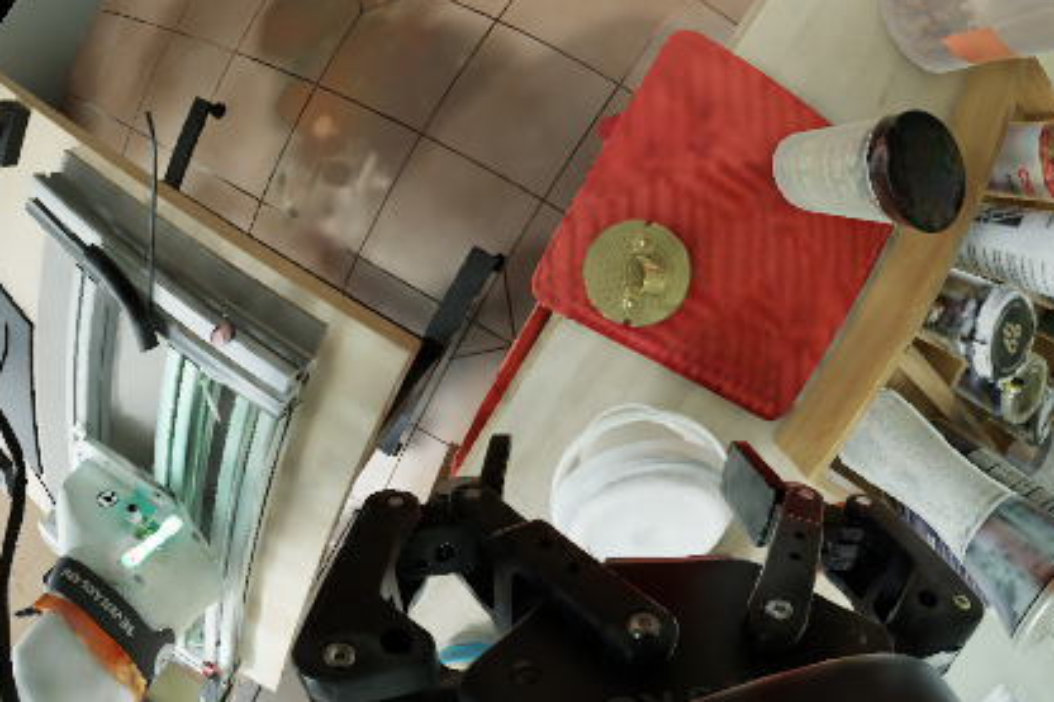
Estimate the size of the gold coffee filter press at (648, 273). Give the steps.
Real span ~ 6.0 cm
Opposite edges: (582, 273), (691, 273)
Span in pixels = 691 - 582 = 109 px
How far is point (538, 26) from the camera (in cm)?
90.3
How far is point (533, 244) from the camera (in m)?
1.100
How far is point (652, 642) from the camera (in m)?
0.063
